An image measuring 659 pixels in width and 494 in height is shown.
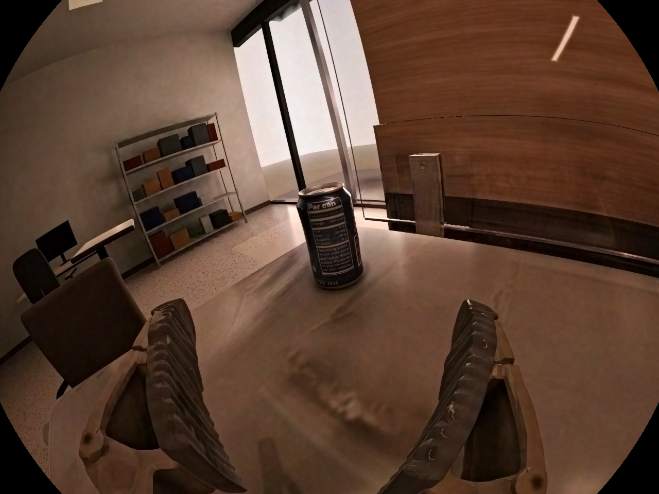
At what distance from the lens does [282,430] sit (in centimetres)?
15.0

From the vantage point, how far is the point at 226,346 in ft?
0.806

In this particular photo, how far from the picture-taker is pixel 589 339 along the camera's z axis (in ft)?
0.422

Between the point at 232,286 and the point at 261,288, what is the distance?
0.057 meters

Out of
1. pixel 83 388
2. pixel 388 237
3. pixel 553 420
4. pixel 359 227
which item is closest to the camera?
pixel 553 420

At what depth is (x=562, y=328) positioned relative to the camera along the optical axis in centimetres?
15.5

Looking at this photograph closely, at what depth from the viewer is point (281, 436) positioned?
0.477 feet

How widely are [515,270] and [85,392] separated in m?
0.574

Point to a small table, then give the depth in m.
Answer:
[106, 238], 0.570 m

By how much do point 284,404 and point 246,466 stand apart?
2.45 inches

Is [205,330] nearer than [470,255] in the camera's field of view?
Yes

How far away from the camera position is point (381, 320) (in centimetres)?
24.1

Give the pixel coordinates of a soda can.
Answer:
(345, 268)

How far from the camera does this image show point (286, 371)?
0.669ft

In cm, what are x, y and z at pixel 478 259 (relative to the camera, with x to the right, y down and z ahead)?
(19.7, 1.7, 29.3)

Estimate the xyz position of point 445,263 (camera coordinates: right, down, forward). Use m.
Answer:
(0.152, 0.022, 0.304)

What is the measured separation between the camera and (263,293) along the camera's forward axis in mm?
331

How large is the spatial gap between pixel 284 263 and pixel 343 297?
14.6 centimetres

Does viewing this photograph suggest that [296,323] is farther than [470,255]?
No
